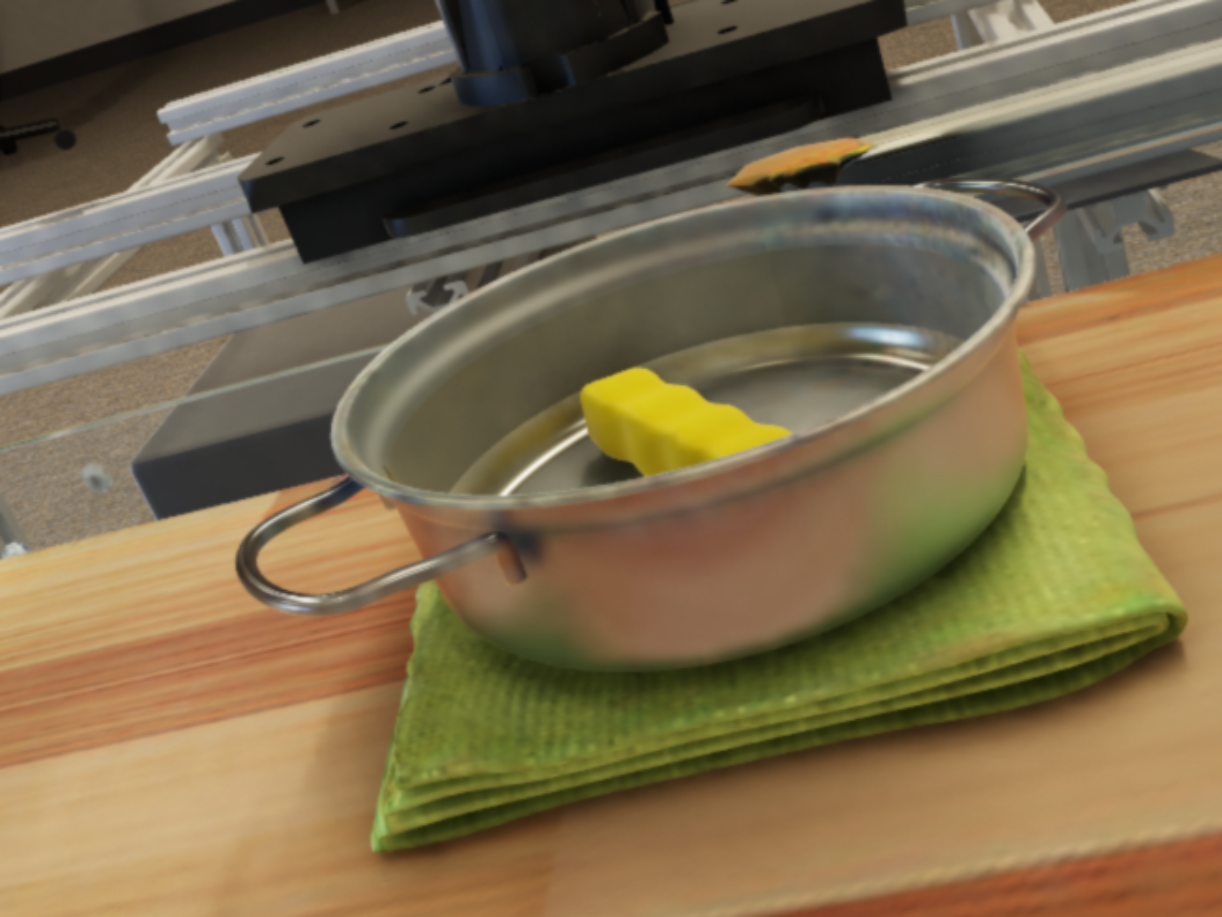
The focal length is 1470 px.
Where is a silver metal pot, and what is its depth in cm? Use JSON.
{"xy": [481, 407], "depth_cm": 23.6}
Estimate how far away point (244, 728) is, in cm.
21.9
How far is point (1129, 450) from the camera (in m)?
0.215
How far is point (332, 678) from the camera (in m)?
0.225
